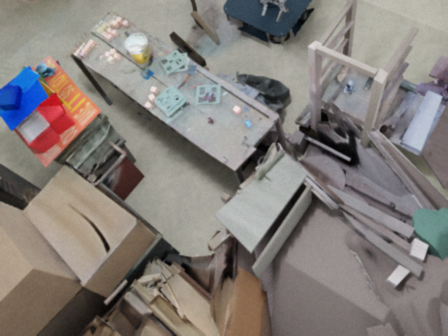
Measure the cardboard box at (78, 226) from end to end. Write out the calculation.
Real span ≈ 64.9 cm
Opposite edges: (37, 193), (130, 269)
Apparent span = √((130 - 37)² + (269 - 193)²) = 120 px
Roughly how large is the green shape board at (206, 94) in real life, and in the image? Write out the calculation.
Real span ≈ 13.6 cm
Opposite edges: (196, 94), (220, 94)
Apparent span = 220 - 196 = 24 px
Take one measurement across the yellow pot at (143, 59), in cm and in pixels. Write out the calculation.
Real span ≈ 9.9 cm
Opposite edges: (134, 58), (149, 51)
Apparent span = √((149 - 134)² + (58 - 51)²) = 17 px
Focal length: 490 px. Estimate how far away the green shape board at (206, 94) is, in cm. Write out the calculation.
Depth = focal length × real span / apparent span = 490 × 13.6 / 24 = 277.7 cm
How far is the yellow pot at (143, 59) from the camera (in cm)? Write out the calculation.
Depth = focal length × real span / apparent span = 490 × 9.9 / 17 = 285.4 cm
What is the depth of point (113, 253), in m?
2.395
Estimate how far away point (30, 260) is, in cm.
208.9
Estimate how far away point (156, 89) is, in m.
2.724
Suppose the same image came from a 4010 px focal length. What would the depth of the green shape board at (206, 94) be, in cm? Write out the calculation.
Depth = focal length × real span / apparent span = 4010 × 13.6 / 24 = 2272.3 cm
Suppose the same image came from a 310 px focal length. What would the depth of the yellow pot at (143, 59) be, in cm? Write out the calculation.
Depth = focal length × real span / apparent span = 310 × 9.9 / 17 = 180.5 cm
